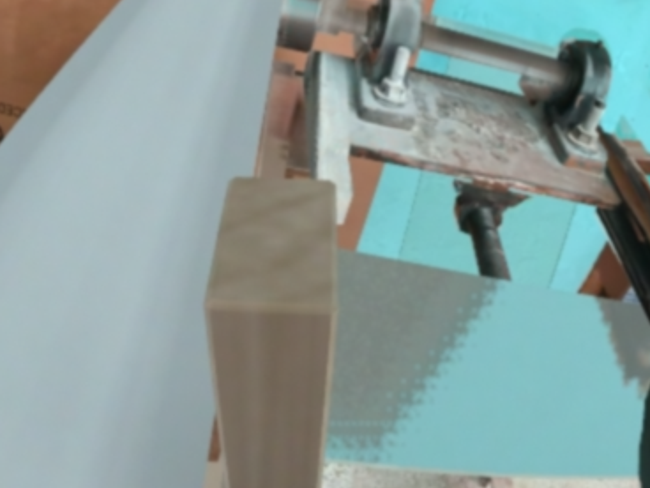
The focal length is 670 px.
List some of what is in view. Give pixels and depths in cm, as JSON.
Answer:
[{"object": "brown wooden stick", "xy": [258, 290], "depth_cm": 10.0}]

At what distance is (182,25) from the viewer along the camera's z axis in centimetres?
37.0

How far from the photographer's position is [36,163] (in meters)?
0.24

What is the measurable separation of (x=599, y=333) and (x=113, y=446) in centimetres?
41.4

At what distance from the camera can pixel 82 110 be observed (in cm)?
27.3

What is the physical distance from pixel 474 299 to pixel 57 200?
1.054ft

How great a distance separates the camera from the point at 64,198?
0.23m

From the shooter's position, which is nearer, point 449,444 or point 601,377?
point 449,444

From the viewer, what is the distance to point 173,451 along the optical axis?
16.9 cm

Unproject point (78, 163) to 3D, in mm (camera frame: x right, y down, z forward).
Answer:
(-95, -30, 245)

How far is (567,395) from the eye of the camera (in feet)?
1.37

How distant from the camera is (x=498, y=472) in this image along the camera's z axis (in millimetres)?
353

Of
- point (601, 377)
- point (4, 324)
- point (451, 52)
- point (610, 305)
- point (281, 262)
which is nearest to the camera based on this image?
point (281, 262)

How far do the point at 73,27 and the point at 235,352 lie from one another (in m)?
1.22

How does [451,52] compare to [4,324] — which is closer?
[4,324]

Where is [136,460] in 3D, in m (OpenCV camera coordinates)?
(-0.048, 0.057, 0.163)

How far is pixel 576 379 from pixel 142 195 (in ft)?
1.07

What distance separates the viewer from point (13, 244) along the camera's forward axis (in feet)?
0.66
